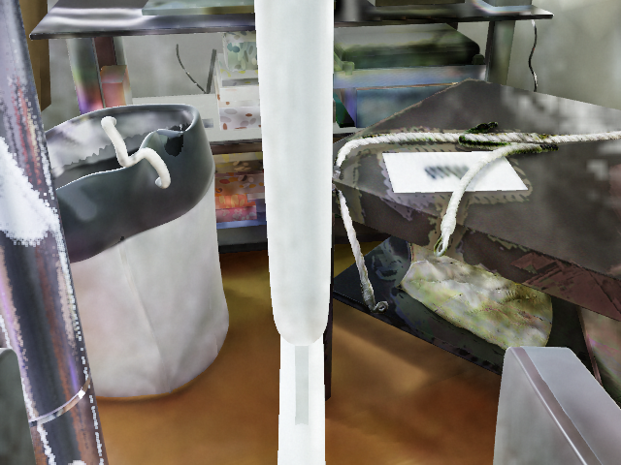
Input: Could you tell me how far to the left or right the spot at (1,63) is from the fingers? Answer in a sentence.
Output: I'd say 1.5in to the left.
Input: Is the spot at (49,248) sitting left or right of the fingertips? Tell me briefly.
Output: Should be left.
Input: What is the projected distance from the fingertips to the spot at (315,363) along the approach direction? Tell me briefly.
Output: Roughly 0.3in.
Input: what is distance of the spot at (1,63) to the camera
Tell me briefly.
Output: Roughly 3.7in from the viewpoint.
Input: Up-down offset from the TCP line to the spot at (49,248), per the wrist camera? Answer in a sentence.
Output: Jog 0.4in up.
Input: Please estimate how far the spot at (49,248) lies ahead of the gripper tips along its pointing axis. Tell me briefly.
Output: Approx. 1.4in.
